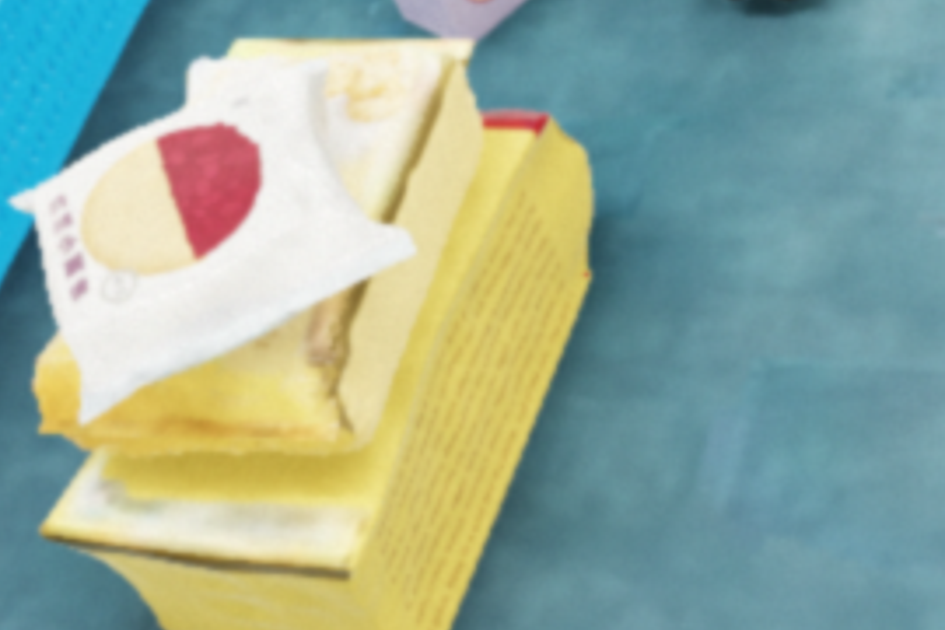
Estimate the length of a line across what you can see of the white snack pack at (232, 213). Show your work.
Real span ≈ 8.0 cm
Edge pixels: (52, 304), (335, 163)
Apparent span = √((335 - 52)² + (304 - 163)²) = 316 px
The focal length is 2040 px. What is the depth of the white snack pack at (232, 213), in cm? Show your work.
Distance = focal length × real span / apparent span = 2040 × 8.0 / 316 = 51.6 cm
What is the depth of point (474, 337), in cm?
60.7
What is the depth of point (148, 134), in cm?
55.0
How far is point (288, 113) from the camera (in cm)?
54.3
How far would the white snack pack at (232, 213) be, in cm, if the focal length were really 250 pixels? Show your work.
Distance = focal length × real span / apparent span = 250 × 8.0 / 316 = 6.3 cm
